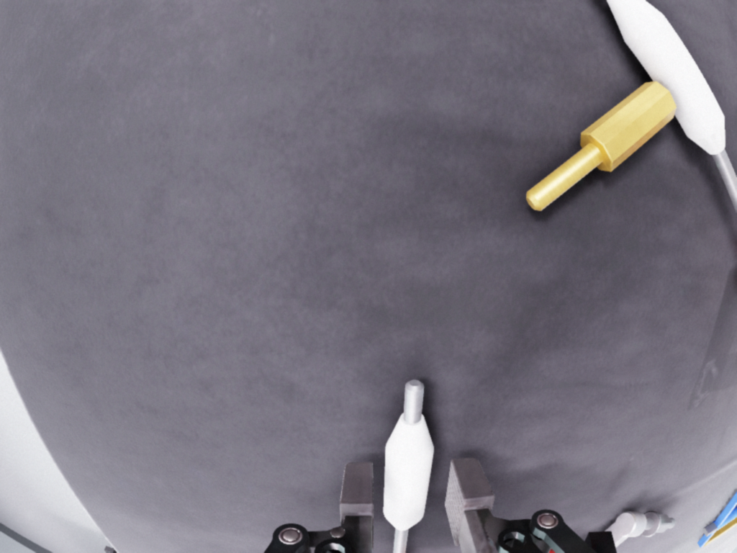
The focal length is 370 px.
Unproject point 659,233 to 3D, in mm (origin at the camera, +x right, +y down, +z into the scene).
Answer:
(80, -12, 80)

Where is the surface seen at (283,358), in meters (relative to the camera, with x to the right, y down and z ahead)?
(-0.021, 0.021, 0.091)

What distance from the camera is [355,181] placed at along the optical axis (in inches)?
3.00

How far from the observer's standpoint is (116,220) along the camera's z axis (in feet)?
0.257

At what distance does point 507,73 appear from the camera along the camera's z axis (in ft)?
0.224

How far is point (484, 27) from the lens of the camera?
0.213 feet

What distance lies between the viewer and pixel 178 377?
93mm

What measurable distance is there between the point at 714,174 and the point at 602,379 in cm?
7.2

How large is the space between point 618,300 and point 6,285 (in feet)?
0.626

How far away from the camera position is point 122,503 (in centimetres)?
11.8

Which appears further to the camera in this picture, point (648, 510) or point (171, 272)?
point (648, 510)

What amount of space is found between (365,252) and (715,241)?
109 millimetres

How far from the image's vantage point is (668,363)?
0.310 feet

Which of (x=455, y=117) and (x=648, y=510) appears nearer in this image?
(x=455, y=117)

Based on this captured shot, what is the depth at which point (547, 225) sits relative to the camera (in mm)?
79

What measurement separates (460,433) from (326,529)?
2.63 inches

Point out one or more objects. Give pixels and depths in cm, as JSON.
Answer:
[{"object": "peg", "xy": [646, 119], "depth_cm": 6.1}, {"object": "crank", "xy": [656, 520], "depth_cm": 11.7}, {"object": "spindle", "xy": [404, 490], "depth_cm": 9.0}]
